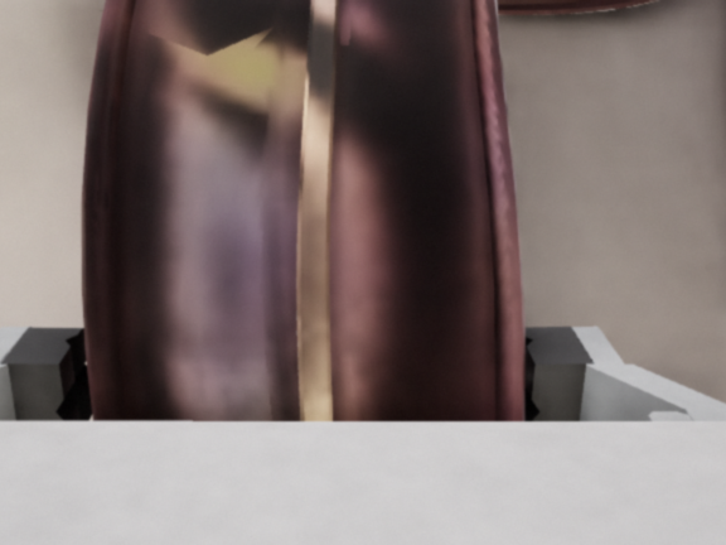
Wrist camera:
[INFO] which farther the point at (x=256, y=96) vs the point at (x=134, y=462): the point at (x=256, y=96)
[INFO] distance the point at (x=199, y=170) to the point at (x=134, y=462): 55 millimetres
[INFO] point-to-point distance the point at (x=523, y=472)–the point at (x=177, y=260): 65 millimetres
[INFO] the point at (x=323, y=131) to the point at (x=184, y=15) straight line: 32 millimetres
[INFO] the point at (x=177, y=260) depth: 133 millimetres
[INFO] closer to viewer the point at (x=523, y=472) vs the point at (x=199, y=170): the point at (x=523, y=472)
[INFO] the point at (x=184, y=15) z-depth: 145 millimetres
